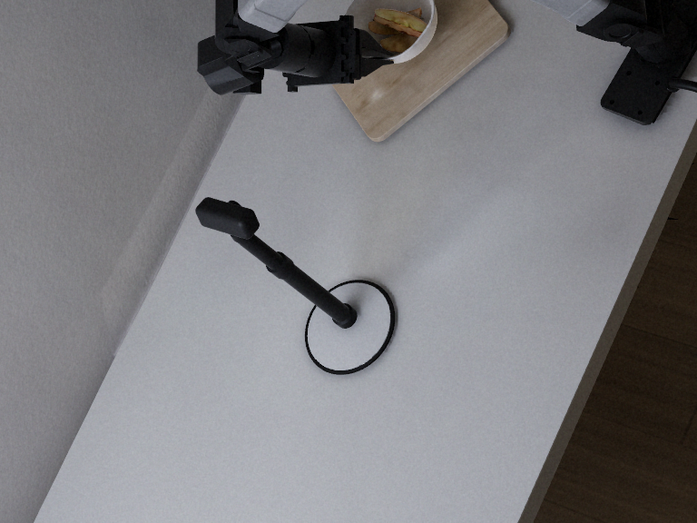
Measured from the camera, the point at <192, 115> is 2.38 m away.
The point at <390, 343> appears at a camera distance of 2.19 m.
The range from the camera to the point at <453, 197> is 2.23 m.
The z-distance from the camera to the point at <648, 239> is 2.09 m.
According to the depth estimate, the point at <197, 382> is 2.30 m from the camera.
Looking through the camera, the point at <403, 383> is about 2.16 m away.
